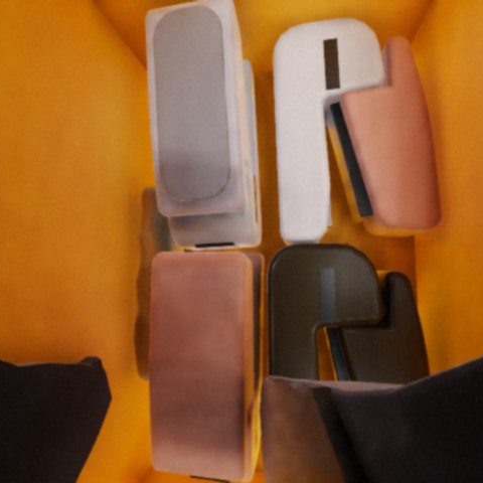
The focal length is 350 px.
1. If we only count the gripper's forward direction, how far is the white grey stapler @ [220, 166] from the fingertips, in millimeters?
22mm.
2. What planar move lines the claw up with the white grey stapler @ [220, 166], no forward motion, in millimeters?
Right by 9mm and up by 43mm.
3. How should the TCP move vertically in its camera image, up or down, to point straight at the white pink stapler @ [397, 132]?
Up.
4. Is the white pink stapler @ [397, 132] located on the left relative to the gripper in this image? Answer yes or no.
No.
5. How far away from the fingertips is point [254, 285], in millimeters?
37mm.
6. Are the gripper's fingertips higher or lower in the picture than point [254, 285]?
Lower.
